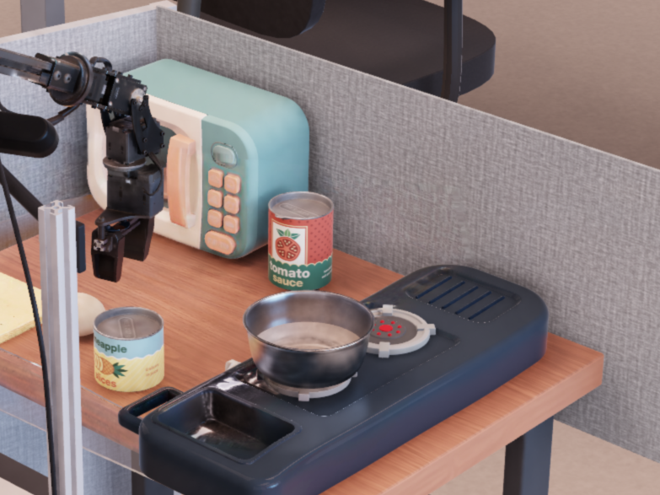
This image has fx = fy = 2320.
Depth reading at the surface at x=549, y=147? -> 2.21 m
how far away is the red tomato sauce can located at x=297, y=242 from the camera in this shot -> 2.31 m
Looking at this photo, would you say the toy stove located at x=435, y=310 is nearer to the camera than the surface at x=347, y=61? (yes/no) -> Yes
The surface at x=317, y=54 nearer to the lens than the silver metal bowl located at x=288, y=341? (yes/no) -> No
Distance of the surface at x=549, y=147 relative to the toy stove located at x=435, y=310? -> 0.19 m
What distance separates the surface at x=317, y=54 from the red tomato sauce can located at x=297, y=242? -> 1.31 m
